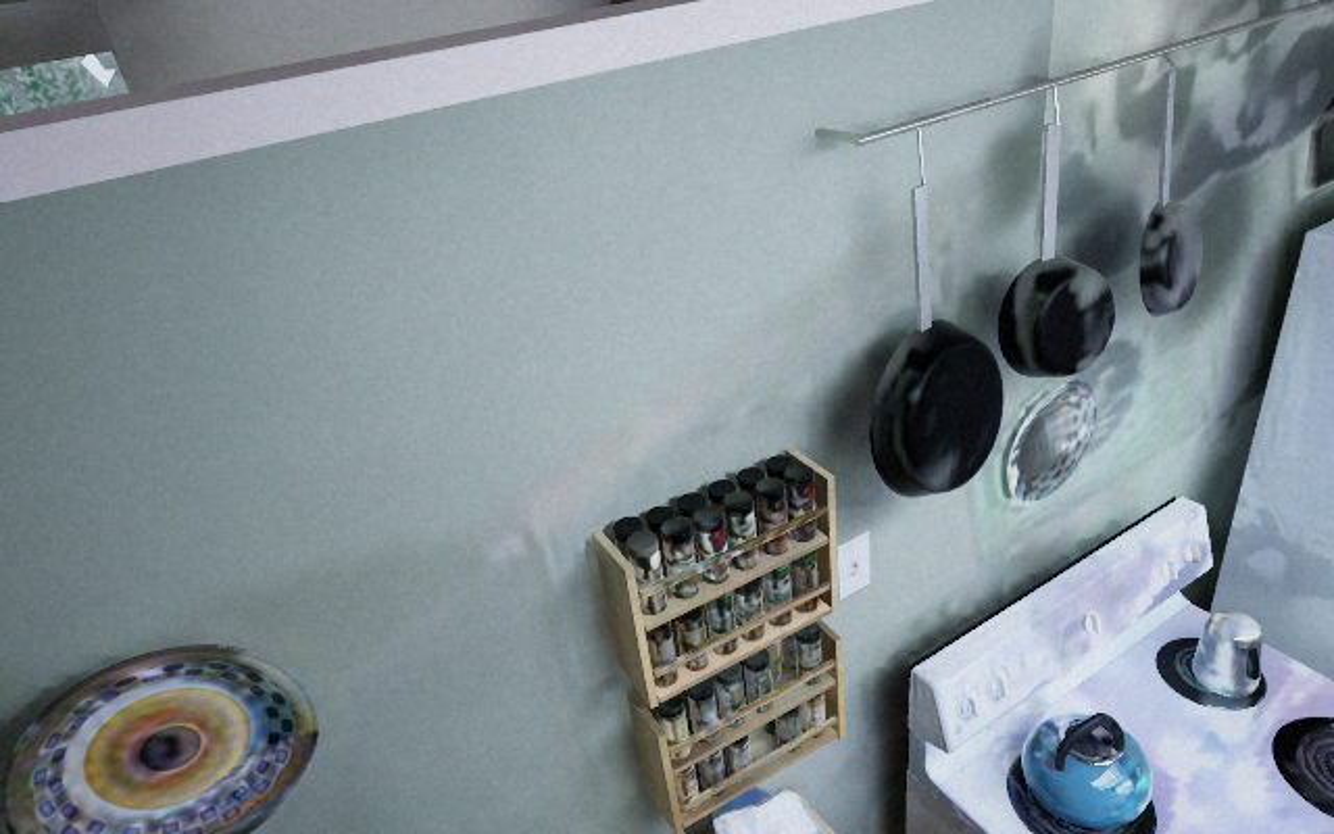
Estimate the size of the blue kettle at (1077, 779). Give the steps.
Real size ~ 18.6 cm
Opposite edges: (1048, 809), (1126, 732)
Size in pixels = sqrt((1126 - 1048)**2 + (809 - 732)**2) = 110 px
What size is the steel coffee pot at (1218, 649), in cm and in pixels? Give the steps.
Real size ~ 16.1 cm
Opposite edges: (1224, 695), (1230, 611)
Size in pixels = sqrt((1230 - 1224)**2 + (695 - 611)**2) = 84 px
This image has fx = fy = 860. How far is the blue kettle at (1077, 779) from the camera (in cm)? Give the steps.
Depth = focal length * real size / size in pixels = 860 * 18.6 / 110 = 145.4 cm
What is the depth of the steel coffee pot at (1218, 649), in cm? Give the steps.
Depth = focal length * real size / size in pixels = 860 * 16.1 / 84 = 164.8 cm
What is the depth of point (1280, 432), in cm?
176.6
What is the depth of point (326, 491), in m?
0.919
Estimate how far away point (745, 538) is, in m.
1.147
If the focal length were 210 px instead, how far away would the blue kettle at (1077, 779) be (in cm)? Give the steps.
Depth = focal length * real size / size in pixels = 210 * 18.6 / 110 = 35.5 cm
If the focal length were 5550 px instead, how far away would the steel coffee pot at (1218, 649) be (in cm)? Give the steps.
Depth = focal length * real size / size in pixels = 5550 * 16.1 / 84 = 1063.8 cm
